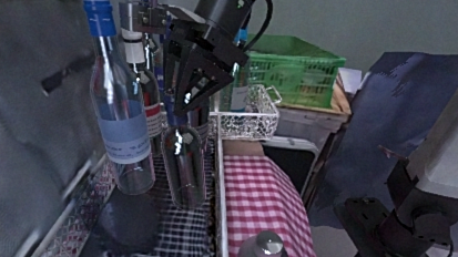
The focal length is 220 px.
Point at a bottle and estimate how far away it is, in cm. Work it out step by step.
Pixel: (187, 193)
Edges: (162, 152), (201, 147)
Size in the image = √((201 - 162)² + (152 - 147)²) = 39 px
True size ≈ 5.6 cm
Distance = focal length × true size / size in the image = 220 × 5.6 / 39 = 31.6 cm
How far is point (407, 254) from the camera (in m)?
0.34
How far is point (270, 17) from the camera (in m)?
0.27
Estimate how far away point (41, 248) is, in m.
0.26
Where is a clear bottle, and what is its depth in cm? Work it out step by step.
Pixel: (123, 113)
Edges: (91, 95), (139, 83)
Size in the image = √((139 - 91)² + (95 - 83)²) = 49 px
True size ≈ 6.9 cm
Distance = focal length × true size / size in the image = 220 × 6.9 / 49 = 31.0 cm
